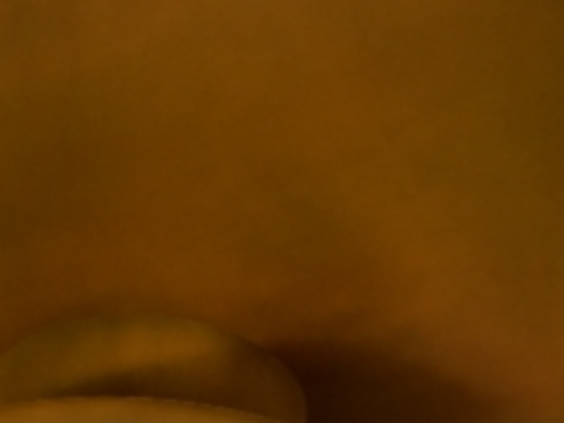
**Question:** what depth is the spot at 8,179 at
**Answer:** It's 81 millimetres away.

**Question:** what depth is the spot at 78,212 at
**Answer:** It's 84 millimetres away.

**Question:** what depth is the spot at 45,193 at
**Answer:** It's 82 millimetres away.

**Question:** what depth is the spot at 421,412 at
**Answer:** It's 102 millimetres away.

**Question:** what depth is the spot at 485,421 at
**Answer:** It's 103 millimetres away.

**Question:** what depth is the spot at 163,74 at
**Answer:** It's 75 millimetres away.

